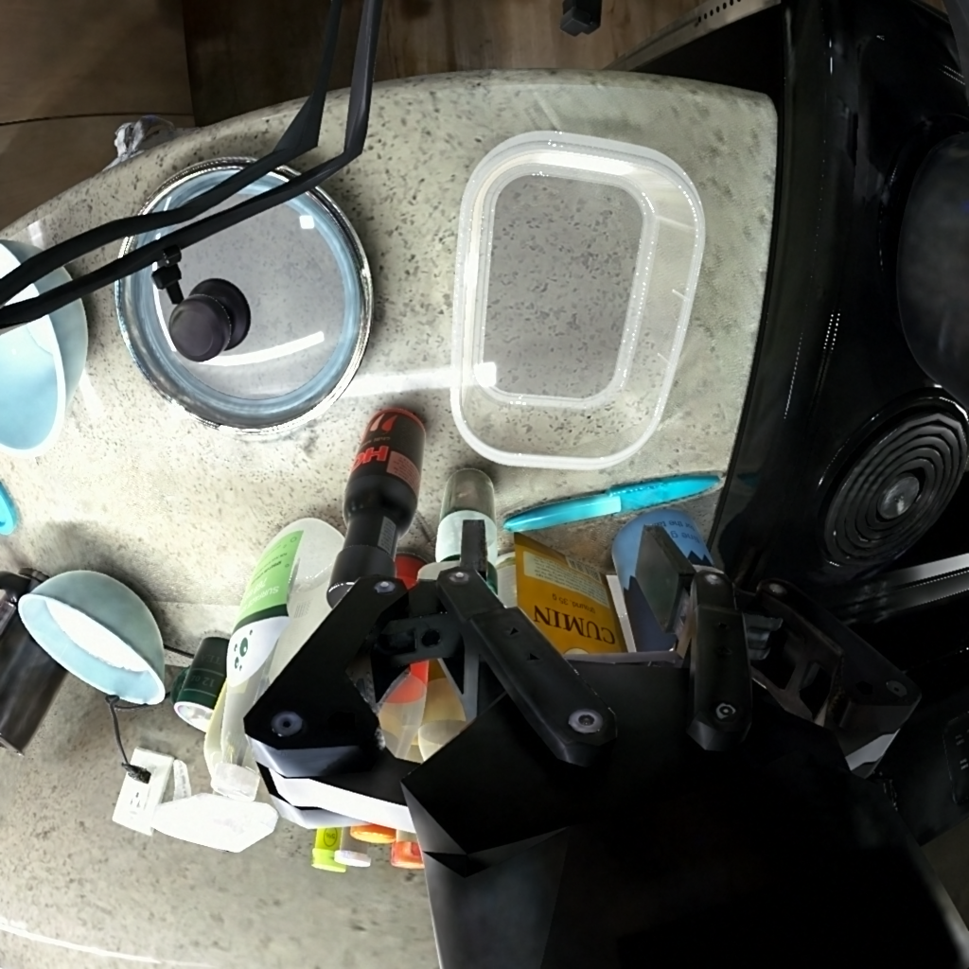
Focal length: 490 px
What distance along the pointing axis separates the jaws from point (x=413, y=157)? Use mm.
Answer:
138 millimeters.
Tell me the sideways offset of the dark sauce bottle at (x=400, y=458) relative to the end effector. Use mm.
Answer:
78 millimeters left.
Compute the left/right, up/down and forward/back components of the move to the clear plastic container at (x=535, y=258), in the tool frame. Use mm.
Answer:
6 millimeters right; 115 millimeters up; 154 millimeters forward.
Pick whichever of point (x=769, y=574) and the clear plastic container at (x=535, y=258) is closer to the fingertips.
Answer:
The clear plastic container at (x=535, y=258).
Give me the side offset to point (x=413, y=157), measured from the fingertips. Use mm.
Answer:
68 millimeters left.
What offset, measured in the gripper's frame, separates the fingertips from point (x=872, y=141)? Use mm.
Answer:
207 millimeters right; 214 millimeters up; 77 millimeters forward.
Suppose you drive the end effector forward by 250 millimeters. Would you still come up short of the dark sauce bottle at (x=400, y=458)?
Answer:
No.
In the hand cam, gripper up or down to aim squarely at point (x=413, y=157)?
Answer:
Up.
